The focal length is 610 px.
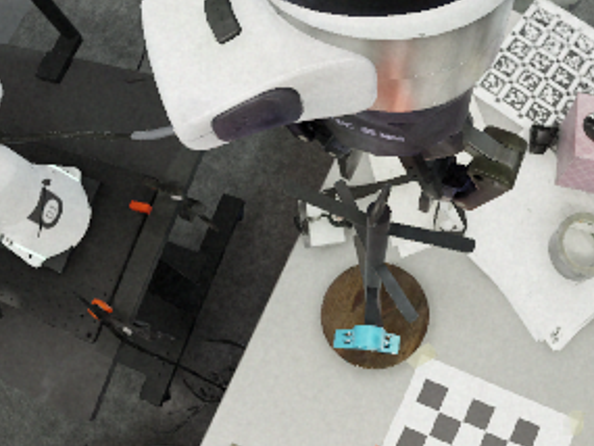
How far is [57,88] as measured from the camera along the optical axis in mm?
1118

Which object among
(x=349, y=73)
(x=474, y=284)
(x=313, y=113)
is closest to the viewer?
(x=349, y=73)

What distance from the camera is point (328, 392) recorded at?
3.009 ft

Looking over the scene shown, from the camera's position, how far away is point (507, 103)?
1.014m

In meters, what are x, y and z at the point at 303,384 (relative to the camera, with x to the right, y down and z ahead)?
(0.011, 0.253, 0.926)

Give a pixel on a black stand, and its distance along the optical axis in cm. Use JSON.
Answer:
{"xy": [390, 284], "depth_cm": 55.6}

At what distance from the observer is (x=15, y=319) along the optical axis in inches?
38.87

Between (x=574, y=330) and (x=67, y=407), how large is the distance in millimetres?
838

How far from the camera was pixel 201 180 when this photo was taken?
1876mm

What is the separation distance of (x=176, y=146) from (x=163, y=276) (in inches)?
18.13

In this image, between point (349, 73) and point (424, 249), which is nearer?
point (349, 73)

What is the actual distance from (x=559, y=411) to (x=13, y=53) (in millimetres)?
1250

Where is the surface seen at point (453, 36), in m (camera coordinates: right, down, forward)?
(0.044, -0.053, 0.163)

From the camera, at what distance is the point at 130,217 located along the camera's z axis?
0.996 m

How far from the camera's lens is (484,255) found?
93.8cm

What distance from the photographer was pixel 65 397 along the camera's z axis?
36.76 inches

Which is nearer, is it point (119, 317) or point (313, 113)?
point (313, 113)

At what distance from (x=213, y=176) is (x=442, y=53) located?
1.733 m
